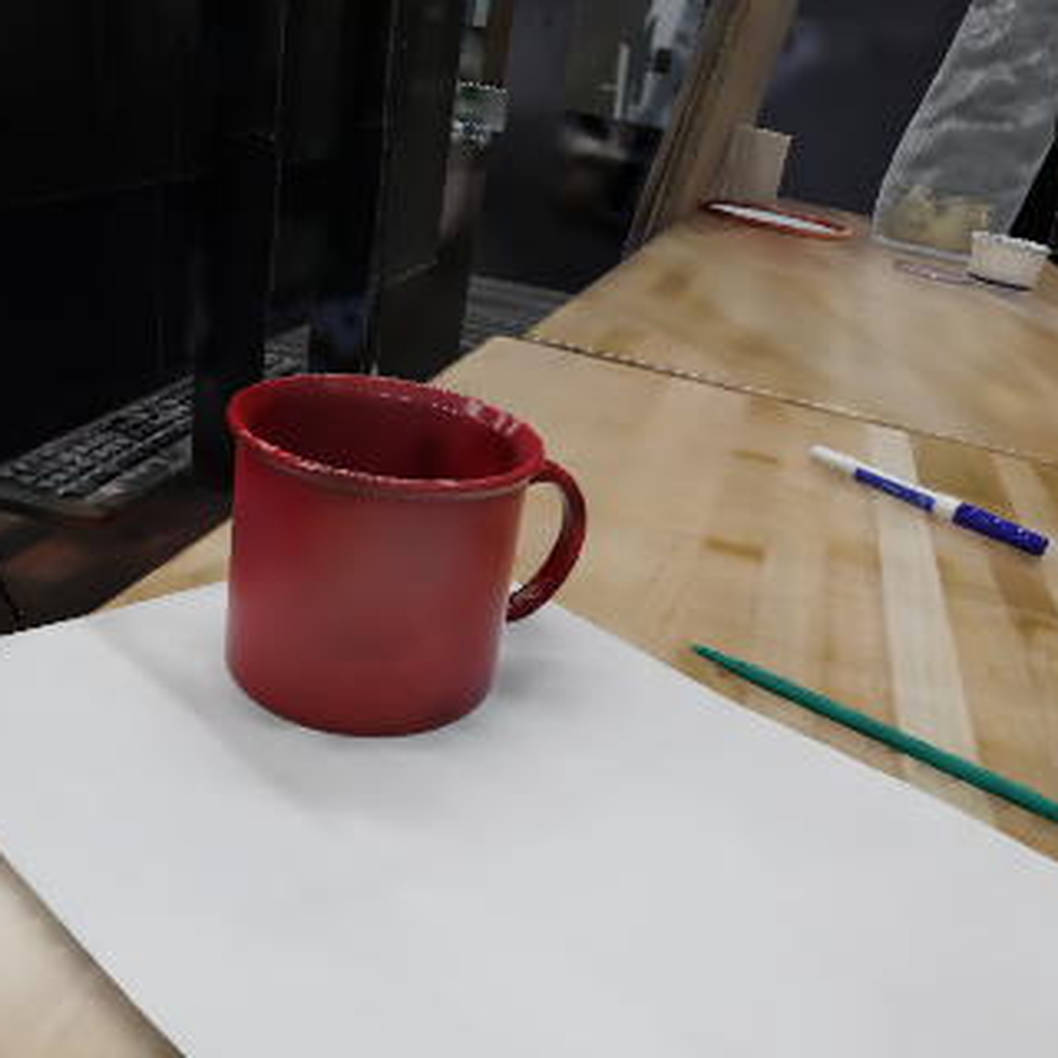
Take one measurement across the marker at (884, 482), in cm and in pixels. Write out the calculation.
Physical size ≈ 8.7 cm
Opposite edges: (810, 453), (955, 511)
Size in pixels = sqrt((955 - 810)^2 + (511 - 453)^2) = 156 px
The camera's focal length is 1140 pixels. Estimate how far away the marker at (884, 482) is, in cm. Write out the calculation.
Distance = focal length * physical size / size in pixels = 1140 * 8.7 / 156 = 63.6 cm
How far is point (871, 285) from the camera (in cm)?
131.4
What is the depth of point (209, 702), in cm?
32.0
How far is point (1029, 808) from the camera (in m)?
0.35
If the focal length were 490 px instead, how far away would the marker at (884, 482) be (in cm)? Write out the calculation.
Distance = focal length * physical size / size in pixels = 490 * 8.7 / 156 = 27.3 cm
